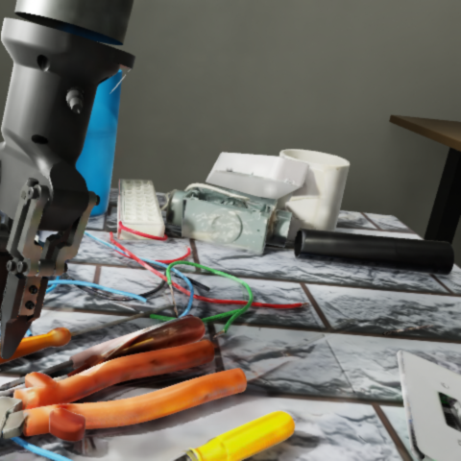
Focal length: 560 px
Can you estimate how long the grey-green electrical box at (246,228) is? 5 inches
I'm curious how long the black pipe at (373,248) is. 6 inches
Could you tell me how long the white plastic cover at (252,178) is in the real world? 4 inches
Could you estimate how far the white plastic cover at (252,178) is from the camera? 24 inches
